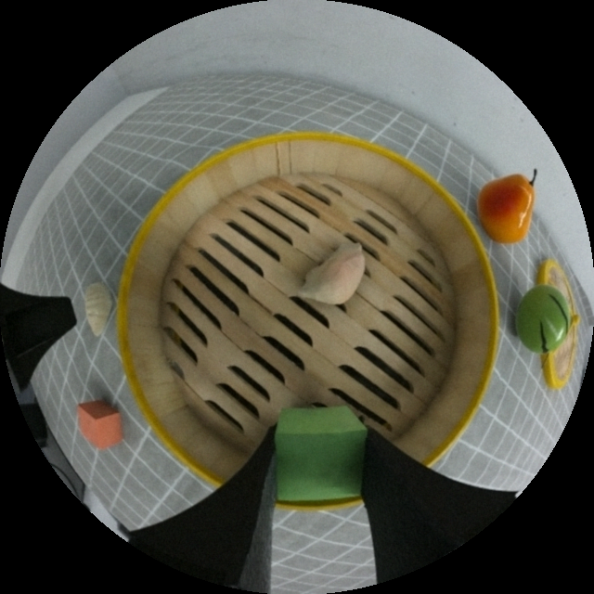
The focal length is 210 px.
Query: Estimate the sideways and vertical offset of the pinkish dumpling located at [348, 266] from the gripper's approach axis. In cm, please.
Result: In the end effector's frame, pointing the fingers straight at the pinkish dumpling located at [348, 266] calls for a shift of 1.8 centimetres to the right and 7.6 centimetres up.
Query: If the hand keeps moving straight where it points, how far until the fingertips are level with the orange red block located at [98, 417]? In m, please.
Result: Approximately 0.018 metres.
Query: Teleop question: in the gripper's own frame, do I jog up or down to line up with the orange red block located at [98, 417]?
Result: To aim directly at the orange red block located at [98, 417], the end effector must shift, in its own frame, down.
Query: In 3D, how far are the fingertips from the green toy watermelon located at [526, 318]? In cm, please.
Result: About 22.6 centimetres.
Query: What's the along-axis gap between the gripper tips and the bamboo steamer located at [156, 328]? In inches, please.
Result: Still 1.5 inches.
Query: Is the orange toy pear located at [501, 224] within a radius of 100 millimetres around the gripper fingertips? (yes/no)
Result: no
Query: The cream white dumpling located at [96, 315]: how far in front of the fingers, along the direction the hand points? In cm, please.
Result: Roughly 5.4 centimetres.
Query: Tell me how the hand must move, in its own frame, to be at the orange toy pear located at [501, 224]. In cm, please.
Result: The gripper should go 20.6 centimetres to the right, 13.5 centimetres up and 6.4 centimetres forward.
